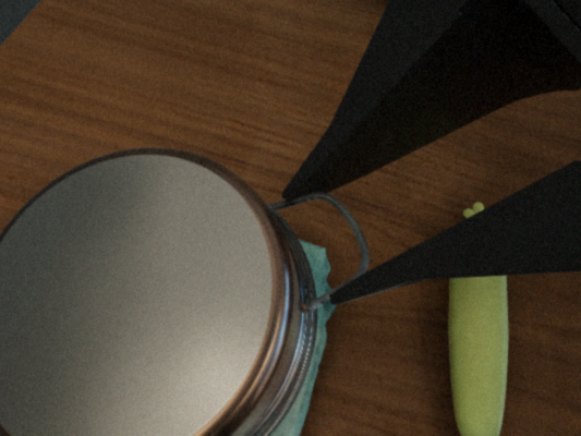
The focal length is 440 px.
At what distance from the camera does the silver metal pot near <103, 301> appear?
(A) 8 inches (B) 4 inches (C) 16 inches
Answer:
B
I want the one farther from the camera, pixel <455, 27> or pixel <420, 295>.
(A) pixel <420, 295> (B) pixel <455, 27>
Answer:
A
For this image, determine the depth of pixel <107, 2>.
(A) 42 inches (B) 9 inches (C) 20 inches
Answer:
B
